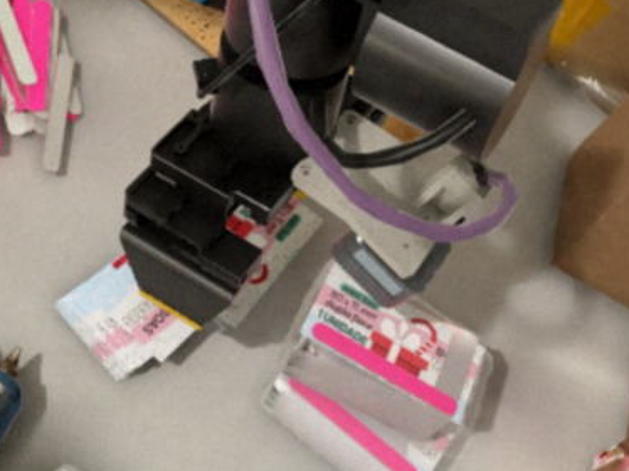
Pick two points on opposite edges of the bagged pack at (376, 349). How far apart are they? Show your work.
Physical size ≈ 10.5 cm
Edge pixels: (301, 308), (480, 407)
Size in pixels = sqrt((480 - 301)^2 + (407 - 308)^2) = 205 px
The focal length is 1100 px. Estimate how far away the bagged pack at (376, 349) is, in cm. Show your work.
Depth = focal length * physical size / size in pixels = 1100 * 10.5 / 205 = 56.3 cm
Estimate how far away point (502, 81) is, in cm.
40.1
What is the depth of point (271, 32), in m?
0.326
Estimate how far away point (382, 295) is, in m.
0.496
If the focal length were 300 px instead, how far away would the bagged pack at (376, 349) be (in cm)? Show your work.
Depth = focal length * physical size / size in pixels = 300 * 10.5 / 205 = 15.4 cm
